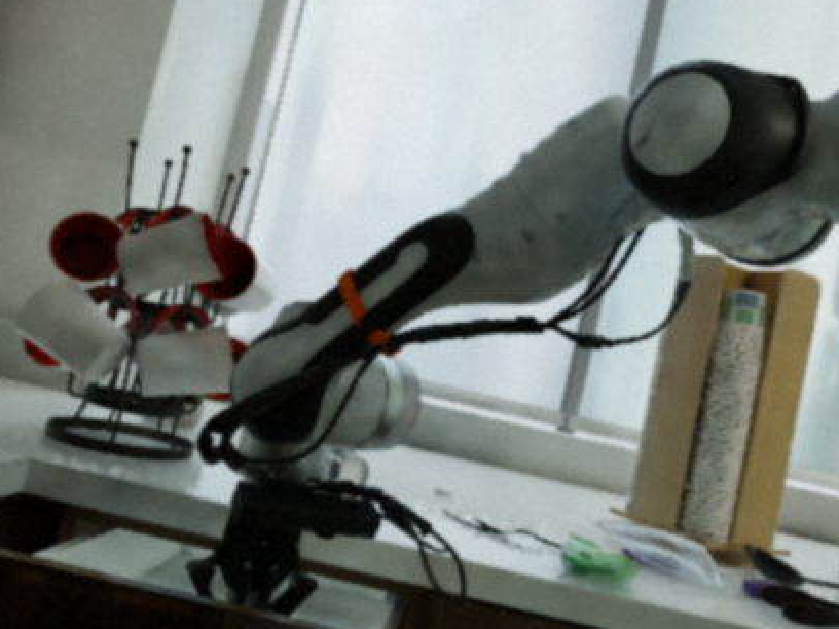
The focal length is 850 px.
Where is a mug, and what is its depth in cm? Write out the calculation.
Position in the image: (169, 251)
Endpoints: (117, 258), (219, 237)
Size in the image = √((219 − 117)² + (258 − 237)²) = 104 px
True size ≈ 13.3 cm
Distance from the camera = focal length × true size ÷ size in the image = 850 × 13.3 ÷ 104 = 108.7 cm
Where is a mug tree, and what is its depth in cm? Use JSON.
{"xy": [124, 403], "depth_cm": 109.3}
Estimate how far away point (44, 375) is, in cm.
155.9
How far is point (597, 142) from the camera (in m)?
0.637
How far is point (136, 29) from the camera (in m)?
1.631
